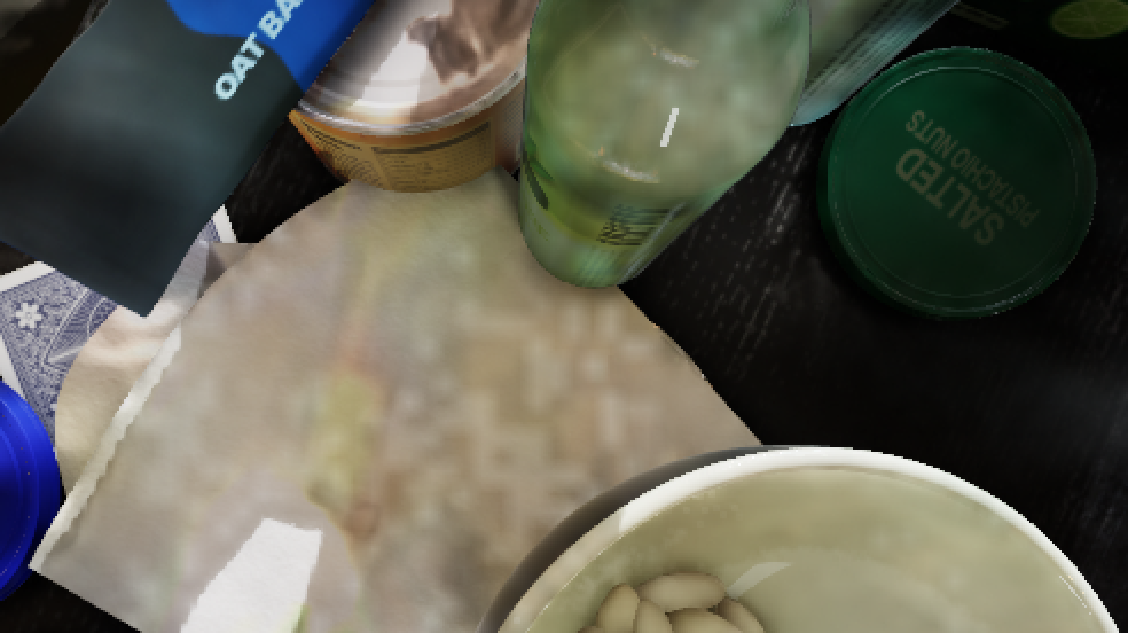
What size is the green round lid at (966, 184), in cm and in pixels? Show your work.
Real size ≈ 8.9 cm
Opposite edges: (816, 184), (1095, 184)
Apparent size = 1095 − 816 = 279 px
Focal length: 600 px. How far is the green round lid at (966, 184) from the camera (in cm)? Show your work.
Depth = focal length × real size ÷ apparent size = 600 × 8.9 ÷ 279 = 19.1 cm
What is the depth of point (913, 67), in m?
0.19
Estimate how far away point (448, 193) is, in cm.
18.1
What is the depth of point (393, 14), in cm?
14.1
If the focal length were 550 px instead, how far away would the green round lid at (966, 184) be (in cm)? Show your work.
Depth = focal length × real size ÷ apparent size = 550 × 8.9 ÷ 279 = 17.5 cm
